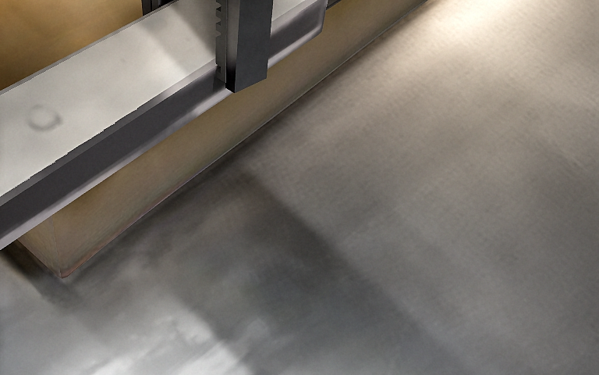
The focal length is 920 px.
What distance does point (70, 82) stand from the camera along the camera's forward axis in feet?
0.756

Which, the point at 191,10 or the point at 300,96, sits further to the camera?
the point at 300,96

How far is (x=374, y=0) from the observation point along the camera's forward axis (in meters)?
0.377

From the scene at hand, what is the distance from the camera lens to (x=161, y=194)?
1.079ft

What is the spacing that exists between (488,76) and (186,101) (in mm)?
185

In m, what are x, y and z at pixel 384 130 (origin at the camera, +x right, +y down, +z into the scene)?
(0.034, -0.022, 0.366)

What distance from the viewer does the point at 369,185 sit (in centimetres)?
34.9

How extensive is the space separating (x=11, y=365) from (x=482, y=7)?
0.255m

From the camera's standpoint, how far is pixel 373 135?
0.364 metres

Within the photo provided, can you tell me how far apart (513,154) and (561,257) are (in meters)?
0.049

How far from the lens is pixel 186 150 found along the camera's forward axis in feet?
1.077

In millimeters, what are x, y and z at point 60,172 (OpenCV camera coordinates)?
(-57, -4, 221)

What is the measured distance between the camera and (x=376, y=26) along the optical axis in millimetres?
388

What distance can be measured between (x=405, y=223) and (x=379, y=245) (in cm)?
1.5

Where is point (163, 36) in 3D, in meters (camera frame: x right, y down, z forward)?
(-0.036, -0.040, 0.243)

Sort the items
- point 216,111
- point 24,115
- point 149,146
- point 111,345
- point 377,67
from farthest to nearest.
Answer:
point 377,67 → point 216,111 → point 111,345 → point 149,146 → point 24,115

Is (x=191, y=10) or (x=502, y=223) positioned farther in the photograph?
(x=502, y=223)

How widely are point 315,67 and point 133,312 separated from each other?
0.124 m

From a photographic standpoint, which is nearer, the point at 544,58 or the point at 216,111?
the point at 216,111

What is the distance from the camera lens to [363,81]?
382 mm

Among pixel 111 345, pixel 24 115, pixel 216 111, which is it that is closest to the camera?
pixel 24 115

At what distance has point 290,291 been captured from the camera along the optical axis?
0.317 metres

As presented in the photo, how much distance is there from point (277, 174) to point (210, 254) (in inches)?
1.73
